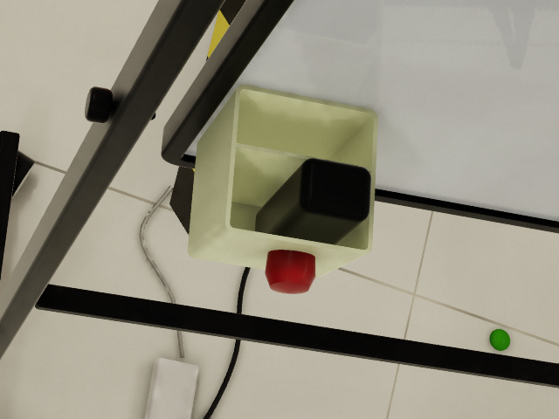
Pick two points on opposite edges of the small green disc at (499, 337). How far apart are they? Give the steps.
Actual size ≈ 3.0 cm
Edge pixels: (499, 329), (499, 350)
Size in pixels = 350 - 329 = 21 px
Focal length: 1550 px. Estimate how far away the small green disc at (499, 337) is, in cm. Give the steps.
Depth = focal length * actual size / size in pixels = 1550 * 3.0 / 21 = 221.4 cm
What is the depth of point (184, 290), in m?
2.022
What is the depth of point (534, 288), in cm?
218.3
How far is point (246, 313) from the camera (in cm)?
203.8
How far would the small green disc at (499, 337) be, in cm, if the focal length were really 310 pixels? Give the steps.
Depth = focal length * actual size / size in pixels = 310 * 3.0 / 21 = 44.3 cm
